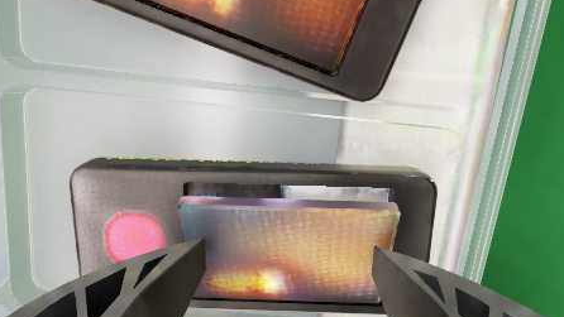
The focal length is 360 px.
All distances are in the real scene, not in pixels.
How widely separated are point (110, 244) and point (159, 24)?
7.8 centimetres

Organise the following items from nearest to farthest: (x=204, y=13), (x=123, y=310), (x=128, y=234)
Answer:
(x=123, y=310) < (x=204, y=13) < (x=128, y=234)

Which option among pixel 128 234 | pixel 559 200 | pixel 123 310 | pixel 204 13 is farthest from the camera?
pixel 559 200

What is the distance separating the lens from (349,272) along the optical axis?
0.415ft

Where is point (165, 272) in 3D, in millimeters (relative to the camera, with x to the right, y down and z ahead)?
(-28, 27, 88)

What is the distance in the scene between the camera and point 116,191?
0.124 metres

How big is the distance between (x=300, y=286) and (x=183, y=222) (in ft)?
0.155

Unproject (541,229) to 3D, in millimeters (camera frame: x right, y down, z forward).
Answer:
(106, 29, 152)

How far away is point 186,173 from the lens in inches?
4.81

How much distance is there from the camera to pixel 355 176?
0.400 feet

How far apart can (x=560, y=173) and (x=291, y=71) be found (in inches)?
4.60

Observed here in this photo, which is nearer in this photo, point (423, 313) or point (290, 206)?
point (423, 313)

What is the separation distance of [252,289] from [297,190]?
0.039 meters

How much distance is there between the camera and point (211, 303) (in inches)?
5.33

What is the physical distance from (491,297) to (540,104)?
3.64 inches

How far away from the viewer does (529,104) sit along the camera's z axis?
13.8 centimetres

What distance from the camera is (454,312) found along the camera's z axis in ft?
0.245

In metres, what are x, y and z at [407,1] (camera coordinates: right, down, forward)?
(0.038, -0.047, 0.107)

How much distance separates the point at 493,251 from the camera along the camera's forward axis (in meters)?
0.155

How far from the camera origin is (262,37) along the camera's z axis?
110mm

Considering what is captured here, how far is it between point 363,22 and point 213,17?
0.151 ft

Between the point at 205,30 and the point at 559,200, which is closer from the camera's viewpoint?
the point at 205,30

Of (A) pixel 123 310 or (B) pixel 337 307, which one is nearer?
(A) pixel 123 310
